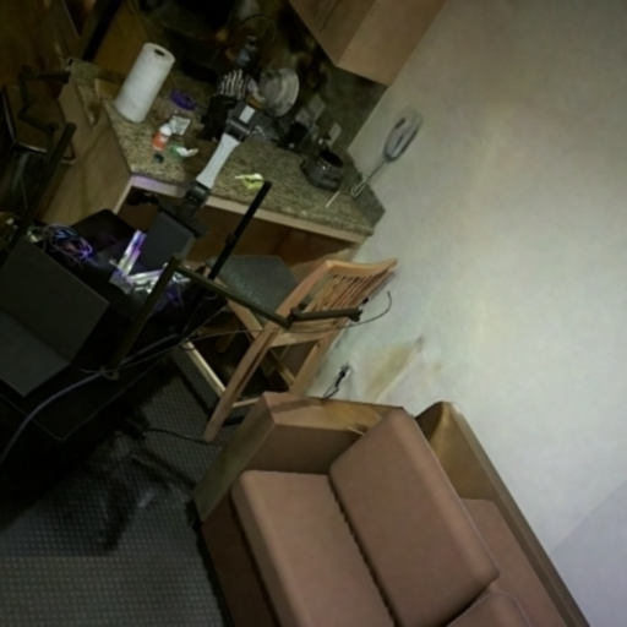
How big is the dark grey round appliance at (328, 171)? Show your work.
True size ≈ 20.2 cm
Opposite edges: (303, 159), (343, 179)
Size in the image = √((343 - 303)² + (179 - 159)²) = 45 px
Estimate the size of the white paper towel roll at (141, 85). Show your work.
True size ≈ 31.0 cm
Opposite edges: (124, 118), (162, 47)
Size in the image = √((162 - 124)² + (118 - 47)²) = 81 px
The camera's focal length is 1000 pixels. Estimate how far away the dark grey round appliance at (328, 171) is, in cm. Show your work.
Distance from the camera = focal length × true size / size in the image = 1000 × 20.2 / 45 = 448.9 cm
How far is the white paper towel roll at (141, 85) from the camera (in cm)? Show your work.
Distance from the camera = focal length × true size / size in the image = 1000 × 31.0 / 81 = 382.7 cm
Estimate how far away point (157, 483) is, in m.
3.95
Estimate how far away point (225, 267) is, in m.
4.19
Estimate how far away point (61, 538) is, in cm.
349.9
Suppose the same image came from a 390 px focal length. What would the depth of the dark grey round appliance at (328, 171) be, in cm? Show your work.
Distance from the camera = focal length × true size / size in the image = 390 × 20.2 / 45 = 175.1 cm
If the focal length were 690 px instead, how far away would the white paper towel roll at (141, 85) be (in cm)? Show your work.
Distance from the camera = focal length × true size / size in the image = 690 × 31.0 / 81 = 264.1 cm
